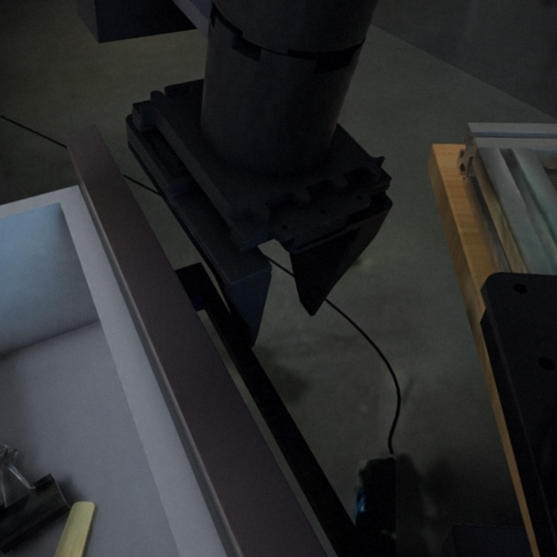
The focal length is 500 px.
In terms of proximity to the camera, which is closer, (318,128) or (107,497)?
(318,128)

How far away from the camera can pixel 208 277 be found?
0.288 meters

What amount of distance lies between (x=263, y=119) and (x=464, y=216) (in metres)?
0.215

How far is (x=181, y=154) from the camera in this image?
210mm

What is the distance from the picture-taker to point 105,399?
29.9 centimetres

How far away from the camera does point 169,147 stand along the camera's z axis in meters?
0.225

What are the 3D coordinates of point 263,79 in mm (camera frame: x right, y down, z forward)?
(-5, -67, 167)

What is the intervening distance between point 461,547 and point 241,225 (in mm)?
742

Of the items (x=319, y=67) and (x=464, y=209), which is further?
(x=464, y=209)

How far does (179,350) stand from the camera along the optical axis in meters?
0.174

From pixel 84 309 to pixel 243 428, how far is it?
0.697ft

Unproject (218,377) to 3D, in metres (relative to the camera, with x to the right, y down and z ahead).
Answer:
(-0.020, 0.032, 0.166)

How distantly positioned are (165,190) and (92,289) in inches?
2.18

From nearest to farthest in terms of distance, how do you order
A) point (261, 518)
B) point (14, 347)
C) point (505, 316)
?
point (261, 518), point (505, 316), point (14, 347)

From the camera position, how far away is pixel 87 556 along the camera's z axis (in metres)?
0.241

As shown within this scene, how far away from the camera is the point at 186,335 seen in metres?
0.179

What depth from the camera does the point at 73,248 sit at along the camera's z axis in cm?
29.5

